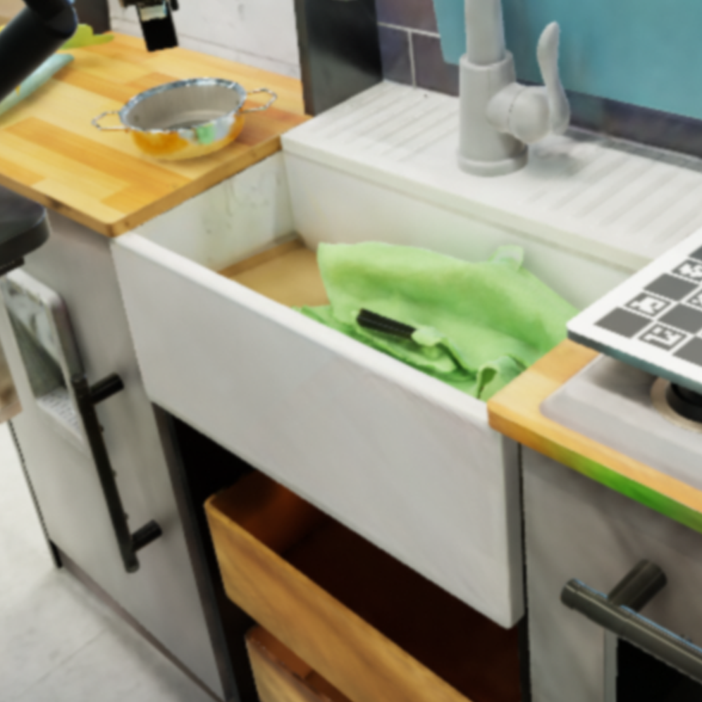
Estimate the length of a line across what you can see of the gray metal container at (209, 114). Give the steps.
True size: about 11.6 cm
Edge pixels: (125, 130), (274, 100)
Size in the image = sqrt((274 - 125)^2 + (130 - 100)^2) = 152 px
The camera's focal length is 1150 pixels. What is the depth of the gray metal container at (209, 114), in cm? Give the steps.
Distance from the camera = focal length * true size / size in the image = 1150 * 11.6 / 152 = 87.8 cm
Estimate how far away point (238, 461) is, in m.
0.958
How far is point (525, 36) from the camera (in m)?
0.761
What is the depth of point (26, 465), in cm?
123.5
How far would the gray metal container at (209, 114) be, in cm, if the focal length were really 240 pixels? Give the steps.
Distance from the camera = focal length * true size / size in the image = 240 * 11.6 / 152 = 18.3 cm
